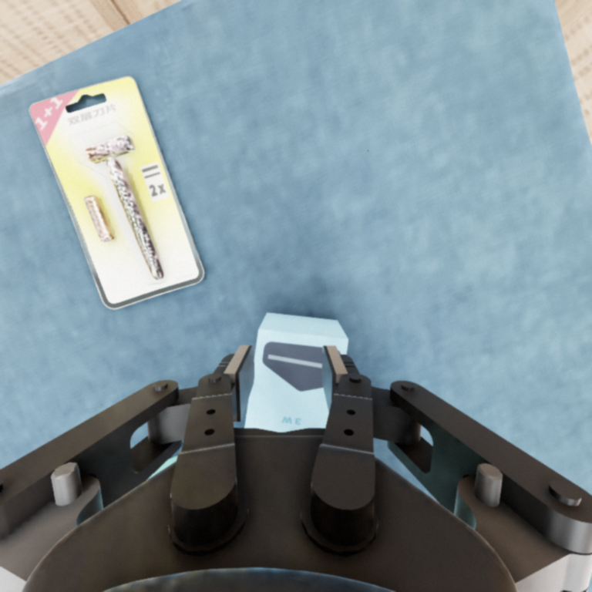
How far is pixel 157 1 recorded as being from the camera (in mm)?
595

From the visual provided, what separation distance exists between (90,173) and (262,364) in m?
0.235

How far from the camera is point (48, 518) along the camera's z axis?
0.204 ft

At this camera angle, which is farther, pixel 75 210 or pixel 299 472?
pixel 75 210

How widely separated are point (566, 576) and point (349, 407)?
0.170 feet

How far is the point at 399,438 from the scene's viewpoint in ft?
0.335

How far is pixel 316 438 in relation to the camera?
78mm

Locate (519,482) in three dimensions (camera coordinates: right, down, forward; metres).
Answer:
(0.050, 0.041, 0.063)

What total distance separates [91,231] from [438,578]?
1.058ft

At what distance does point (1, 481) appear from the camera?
6.1cm

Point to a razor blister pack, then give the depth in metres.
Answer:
(163, 257), 0.267 metres

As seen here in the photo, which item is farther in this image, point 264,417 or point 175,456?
point 175,456

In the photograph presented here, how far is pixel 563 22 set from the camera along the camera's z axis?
1.533 ft

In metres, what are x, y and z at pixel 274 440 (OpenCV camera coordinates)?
(-0.006, 0.040, 0.078)

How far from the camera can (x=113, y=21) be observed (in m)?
0.585

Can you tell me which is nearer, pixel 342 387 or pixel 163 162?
pixel 342 387

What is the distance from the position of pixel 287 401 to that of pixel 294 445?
14.5 centimetres

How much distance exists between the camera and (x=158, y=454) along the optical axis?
98 millimetres
